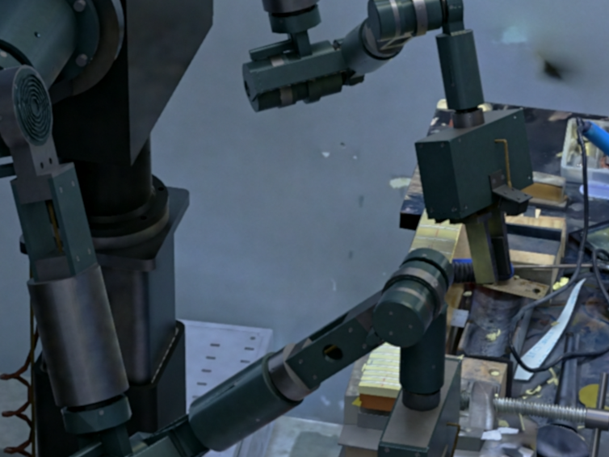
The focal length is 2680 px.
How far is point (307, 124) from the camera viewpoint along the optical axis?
3.740 metres

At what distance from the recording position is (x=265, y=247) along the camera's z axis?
12.673 feet

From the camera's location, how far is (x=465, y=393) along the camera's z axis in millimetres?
2722

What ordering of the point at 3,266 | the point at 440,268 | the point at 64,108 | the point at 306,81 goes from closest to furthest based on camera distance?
the point at 440,268
the point at 64,108
the point at 306,81
the point at 3,266

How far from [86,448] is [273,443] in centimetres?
159.5

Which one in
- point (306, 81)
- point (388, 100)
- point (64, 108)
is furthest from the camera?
point (388, 100)

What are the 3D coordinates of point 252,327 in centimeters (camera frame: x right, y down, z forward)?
(-7.5, 14.3, 388.4)

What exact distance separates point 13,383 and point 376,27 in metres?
1.469

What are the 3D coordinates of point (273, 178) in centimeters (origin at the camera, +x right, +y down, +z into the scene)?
(-4.4, -7.0, 379.9)

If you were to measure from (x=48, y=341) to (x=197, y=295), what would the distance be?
158.5 centimetres

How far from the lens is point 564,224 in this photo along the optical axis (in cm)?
309.8

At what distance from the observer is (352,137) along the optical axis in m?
3.733

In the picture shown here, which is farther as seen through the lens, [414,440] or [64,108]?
[64,108]

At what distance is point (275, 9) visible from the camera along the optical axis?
3048mm

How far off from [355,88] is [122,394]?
4.467 feet

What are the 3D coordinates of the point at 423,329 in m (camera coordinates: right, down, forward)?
(0.098, 0.083, 2.217)

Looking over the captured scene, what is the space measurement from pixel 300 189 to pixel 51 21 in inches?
53.78

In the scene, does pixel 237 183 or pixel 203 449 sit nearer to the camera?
pixel 203 449

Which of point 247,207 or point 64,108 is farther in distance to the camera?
point 247,207

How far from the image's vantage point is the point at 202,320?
12.978 ft

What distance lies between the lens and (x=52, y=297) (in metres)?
2.337

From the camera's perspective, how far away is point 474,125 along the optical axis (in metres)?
2.798

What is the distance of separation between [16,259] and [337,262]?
0.491 metres
